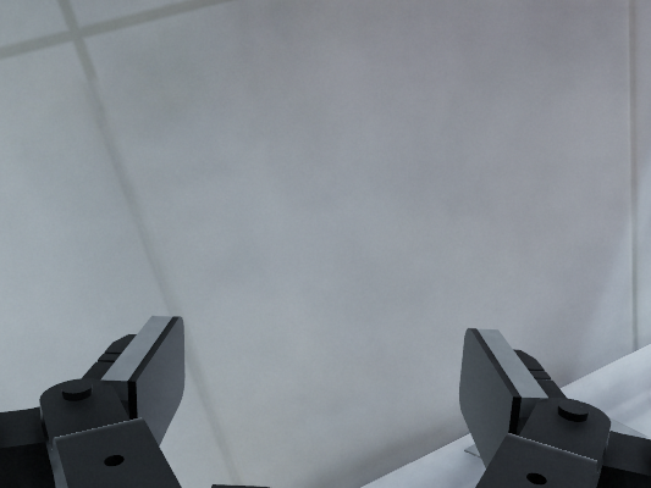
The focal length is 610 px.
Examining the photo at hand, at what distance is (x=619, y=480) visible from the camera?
0.323 feet

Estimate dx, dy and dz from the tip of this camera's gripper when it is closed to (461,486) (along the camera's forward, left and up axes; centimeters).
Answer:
(21.7, -8.2, -11.8)

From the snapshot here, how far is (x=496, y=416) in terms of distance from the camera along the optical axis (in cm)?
12.1

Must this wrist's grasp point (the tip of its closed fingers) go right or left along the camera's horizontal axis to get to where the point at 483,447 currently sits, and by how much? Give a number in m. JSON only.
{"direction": "right", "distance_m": 0.034}

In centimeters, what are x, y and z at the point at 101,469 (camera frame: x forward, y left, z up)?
(7.6, 2.8, -2.8)

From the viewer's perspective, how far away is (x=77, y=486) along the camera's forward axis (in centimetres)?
7.3

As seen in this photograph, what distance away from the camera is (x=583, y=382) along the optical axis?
397 mm

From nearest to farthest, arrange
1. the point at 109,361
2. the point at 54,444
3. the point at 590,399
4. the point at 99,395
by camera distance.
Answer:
the point at 54,444, the point at 99,395, the point at 109,361, the point at 590,399

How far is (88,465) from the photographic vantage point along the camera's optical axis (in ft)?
0.251

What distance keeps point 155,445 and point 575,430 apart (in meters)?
0.066

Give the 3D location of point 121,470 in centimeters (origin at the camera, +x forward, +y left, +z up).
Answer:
(7.6, 2.6, -2.8)

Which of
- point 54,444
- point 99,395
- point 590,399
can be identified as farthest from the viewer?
point 590,399

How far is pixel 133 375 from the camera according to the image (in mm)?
114

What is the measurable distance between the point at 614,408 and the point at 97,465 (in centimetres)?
39.6

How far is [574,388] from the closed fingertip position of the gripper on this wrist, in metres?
0.298

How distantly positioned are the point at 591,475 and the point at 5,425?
0.302 ft

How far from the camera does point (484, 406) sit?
130mm

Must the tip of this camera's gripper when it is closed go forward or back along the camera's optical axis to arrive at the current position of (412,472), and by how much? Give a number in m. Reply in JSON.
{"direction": "forward", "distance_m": 0.210}

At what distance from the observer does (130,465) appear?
0.252 ft

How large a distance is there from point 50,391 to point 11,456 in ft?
0.039

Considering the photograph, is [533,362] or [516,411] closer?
[516,411]

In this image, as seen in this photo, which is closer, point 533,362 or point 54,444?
point 54,444

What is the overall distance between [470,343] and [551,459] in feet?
0.200

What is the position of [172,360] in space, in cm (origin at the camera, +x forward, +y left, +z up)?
(13.9, 3.5, -2.7)

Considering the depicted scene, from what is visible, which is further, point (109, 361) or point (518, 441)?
point (109, 361)

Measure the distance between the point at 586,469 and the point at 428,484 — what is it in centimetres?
30.4

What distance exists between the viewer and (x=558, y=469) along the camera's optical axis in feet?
0.264
